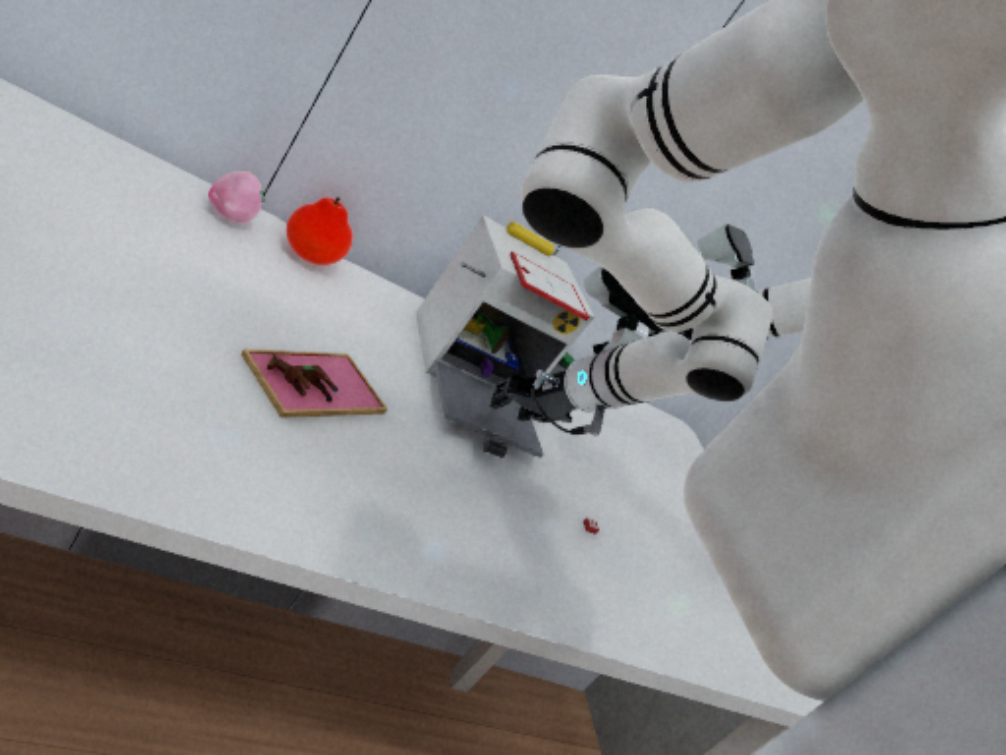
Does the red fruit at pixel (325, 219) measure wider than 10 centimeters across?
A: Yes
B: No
B
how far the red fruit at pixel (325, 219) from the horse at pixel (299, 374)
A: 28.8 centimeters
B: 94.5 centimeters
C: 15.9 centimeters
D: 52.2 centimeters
A
